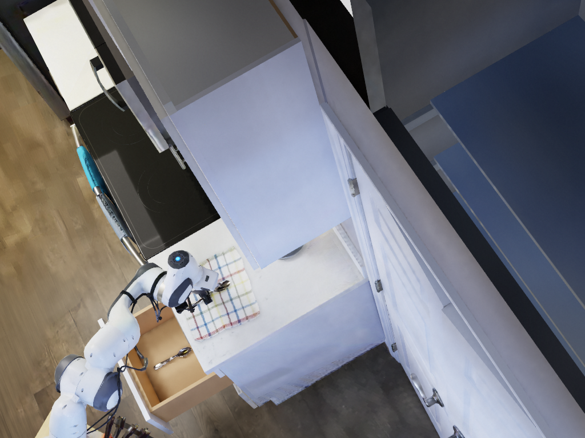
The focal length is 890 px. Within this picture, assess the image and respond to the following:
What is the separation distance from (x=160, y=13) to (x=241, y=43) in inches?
8.10

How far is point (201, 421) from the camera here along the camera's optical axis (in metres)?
3.91

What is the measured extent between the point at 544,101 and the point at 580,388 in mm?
837

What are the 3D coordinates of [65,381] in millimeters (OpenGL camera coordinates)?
(-668, -479, -2629)

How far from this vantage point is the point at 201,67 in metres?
1.85

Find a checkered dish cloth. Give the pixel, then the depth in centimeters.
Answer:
[217, 317], 310.7 centimeters

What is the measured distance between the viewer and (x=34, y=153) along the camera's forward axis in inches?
181.96

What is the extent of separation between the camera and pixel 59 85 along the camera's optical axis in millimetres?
3624

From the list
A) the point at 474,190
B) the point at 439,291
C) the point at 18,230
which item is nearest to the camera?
the point at 439,291

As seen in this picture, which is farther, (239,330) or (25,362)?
(25,362)

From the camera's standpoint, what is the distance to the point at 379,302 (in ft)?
10.41

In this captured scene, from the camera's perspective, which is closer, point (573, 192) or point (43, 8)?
point (573, 192)

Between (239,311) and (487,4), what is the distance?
1470mm

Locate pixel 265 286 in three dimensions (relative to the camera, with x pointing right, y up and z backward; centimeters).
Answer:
(-9.3, -23.5, -312.7)

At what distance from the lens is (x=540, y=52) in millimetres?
2300

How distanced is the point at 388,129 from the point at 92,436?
1.82 m

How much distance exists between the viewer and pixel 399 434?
3745 mm

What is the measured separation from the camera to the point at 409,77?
2.16 metres
